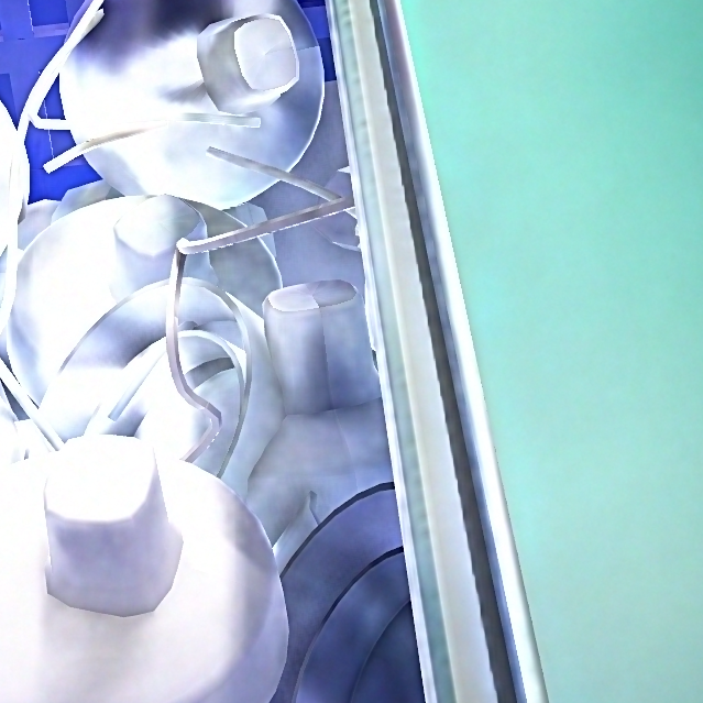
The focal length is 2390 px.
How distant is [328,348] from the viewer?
2.532ft

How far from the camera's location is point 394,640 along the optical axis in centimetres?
70.1

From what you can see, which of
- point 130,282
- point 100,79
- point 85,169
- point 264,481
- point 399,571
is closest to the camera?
point 399,571

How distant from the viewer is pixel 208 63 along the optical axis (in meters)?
0.962

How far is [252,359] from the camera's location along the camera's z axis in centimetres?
77.0

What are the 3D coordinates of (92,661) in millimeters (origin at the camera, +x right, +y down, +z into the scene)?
(-67, 80, 621)

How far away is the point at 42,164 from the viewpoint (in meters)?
1.076

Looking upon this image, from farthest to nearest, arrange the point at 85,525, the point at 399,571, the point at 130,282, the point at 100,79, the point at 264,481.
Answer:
the point at 100,79, the point at 130,282, the point at 264,481, the point at 399,571, the point at 85,525

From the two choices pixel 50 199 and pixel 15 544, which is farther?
pixel 50 199

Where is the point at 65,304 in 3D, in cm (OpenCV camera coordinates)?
(-10.8, -1.8, 90.4)

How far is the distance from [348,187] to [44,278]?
142 mm

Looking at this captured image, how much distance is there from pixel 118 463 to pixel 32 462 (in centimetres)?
6.3

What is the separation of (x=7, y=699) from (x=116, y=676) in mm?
29

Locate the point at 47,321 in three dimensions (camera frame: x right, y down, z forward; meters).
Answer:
(-0.114, -0.011, 0.902)

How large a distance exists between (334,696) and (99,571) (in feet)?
0.358

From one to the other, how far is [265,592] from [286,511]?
0.382 ft

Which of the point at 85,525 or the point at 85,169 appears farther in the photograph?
the point at 85,169

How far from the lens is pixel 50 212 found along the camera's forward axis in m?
1.055

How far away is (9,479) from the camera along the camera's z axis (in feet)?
2.204

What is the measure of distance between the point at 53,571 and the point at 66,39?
0.404m

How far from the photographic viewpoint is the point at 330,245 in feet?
3.349

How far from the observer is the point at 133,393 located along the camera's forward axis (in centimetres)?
82.5

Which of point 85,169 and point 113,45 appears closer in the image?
point 113,45
